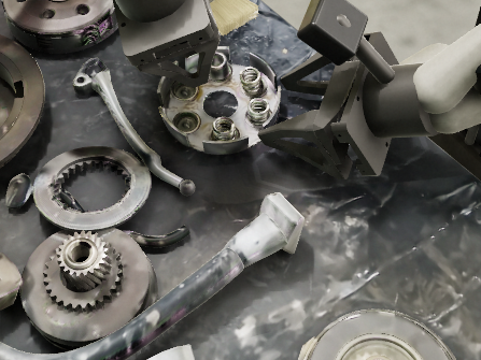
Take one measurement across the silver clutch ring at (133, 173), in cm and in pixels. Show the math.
Physical size ≈ 9.5 cm
Opposite edges: (33, 189), (150, 189)
Apparent size = 150 − 33 = 117 px
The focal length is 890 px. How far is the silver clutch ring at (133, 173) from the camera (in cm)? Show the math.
Distance = focal length × physical size ÷ apparent size = 890 × 9.5 ÷ 117 = 72.3 cm
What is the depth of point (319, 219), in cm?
72.0
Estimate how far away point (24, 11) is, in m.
0.829
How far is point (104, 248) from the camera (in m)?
0.654
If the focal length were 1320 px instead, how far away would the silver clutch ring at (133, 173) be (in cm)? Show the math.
Distance = focal length × physical size ÷ apparent size = 1320 × 9.5 ÷ 117 = 107.2 cm
